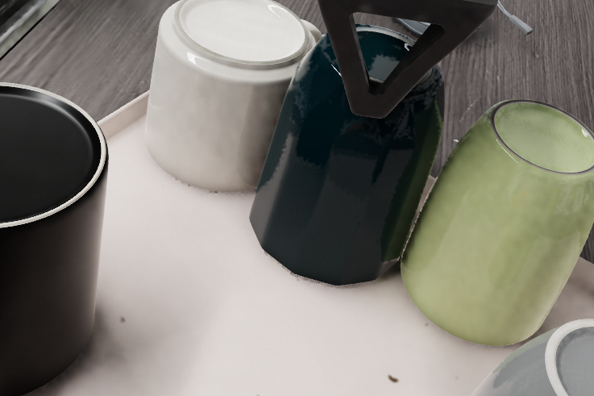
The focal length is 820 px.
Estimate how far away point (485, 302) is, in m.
0.388
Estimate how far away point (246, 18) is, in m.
0.444
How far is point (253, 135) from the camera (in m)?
0.424
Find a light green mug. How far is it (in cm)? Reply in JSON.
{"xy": [531, 221], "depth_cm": 36.2}
